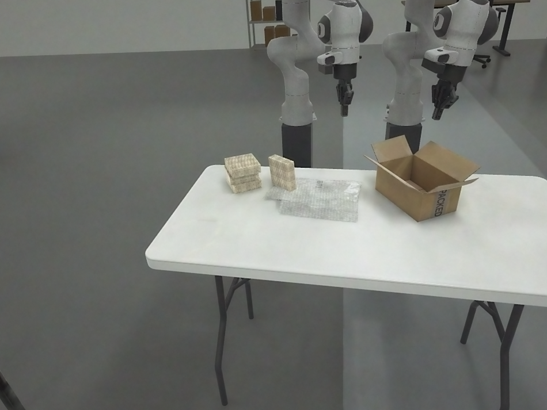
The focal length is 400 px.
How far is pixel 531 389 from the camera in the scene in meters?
1.553

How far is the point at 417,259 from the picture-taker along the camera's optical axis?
1.054 m

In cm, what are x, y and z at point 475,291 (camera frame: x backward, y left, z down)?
(-96.2, -47.7, 20.4)

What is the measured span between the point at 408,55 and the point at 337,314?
47.12 inches

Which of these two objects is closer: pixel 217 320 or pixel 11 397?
pixel 11 397

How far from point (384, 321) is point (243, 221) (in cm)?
99.2

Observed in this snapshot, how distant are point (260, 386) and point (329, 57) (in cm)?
126.0

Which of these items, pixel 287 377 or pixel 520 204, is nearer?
pixel 520 204

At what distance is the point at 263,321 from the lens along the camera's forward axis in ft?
6.246

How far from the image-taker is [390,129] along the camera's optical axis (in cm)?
185.9

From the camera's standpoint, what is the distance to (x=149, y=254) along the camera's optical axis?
1.130 m

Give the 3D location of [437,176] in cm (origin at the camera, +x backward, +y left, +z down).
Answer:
(-127.3, -51.2, -9.0)

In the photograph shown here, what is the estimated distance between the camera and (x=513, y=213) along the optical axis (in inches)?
47.71

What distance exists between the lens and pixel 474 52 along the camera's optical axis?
3.822ft

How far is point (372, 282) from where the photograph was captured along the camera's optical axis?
39.69 inches

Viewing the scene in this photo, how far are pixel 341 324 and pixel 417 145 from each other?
90.1 centimetres

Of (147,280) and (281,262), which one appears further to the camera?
(147,280)

